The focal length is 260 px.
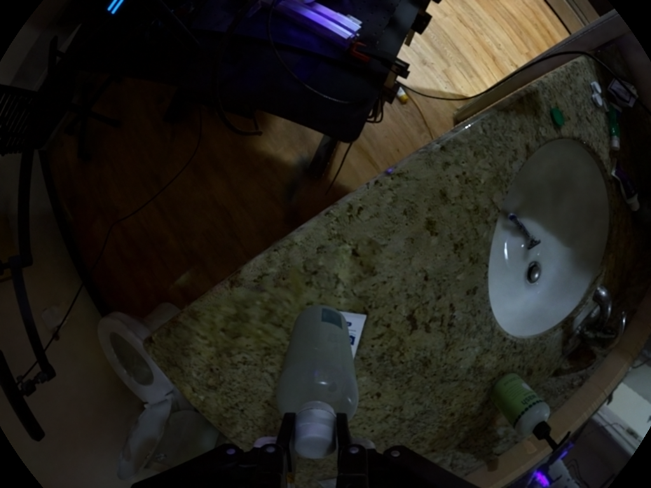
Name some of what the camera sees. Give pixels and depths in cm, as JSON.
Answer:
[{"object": "office chair", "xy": [86, 109], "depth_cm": 92.0}, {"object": "cord", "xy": [336, 101], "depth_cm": 36.9}, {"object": "toilet seat", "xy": [158, 392], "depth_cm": 82.7}, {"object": "plastic bottle", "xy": [322, 330], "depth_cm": 20.5}, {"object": "sink faucet", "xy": [601, 337], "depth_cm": 26.5}, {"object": "toilet lid", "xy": [156, 415], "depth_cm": 75.5}]

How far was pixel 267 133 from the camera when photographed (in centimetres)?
108.0

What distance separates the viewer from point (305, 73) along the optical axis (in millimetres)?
384

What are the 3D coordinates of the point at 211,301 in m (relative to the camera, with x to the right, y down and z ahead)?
(-0.159, 0.080, 0.328)

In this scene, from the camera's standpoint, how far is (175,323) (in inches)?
13.19

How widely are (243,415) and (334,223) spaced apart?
360mm

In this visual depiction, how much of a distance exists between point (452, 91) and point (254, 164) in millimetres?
1050

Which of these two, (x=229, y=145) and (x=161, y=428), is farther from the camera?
(x=229, y=145)

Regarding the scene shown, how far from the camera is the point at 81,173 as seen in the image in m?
1.097

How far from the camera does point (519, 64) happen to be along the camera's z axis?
3.209 feet

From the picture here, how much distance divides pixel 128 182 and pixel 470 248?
1564mm

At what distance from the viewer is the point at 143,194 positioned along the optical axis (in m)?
1.122

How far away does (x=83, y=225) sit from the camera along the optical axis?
1.148m

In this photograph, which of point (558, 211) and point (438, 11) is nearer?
point (558, 211)

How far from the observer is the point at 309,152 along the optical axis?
1.093 meters

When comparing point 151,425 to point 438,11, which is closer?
point 151,425

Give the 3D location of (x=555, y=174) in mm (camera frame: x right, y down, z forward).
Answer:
(508, -154, 393)

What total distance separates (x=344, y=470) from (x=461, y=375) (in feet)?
1.209
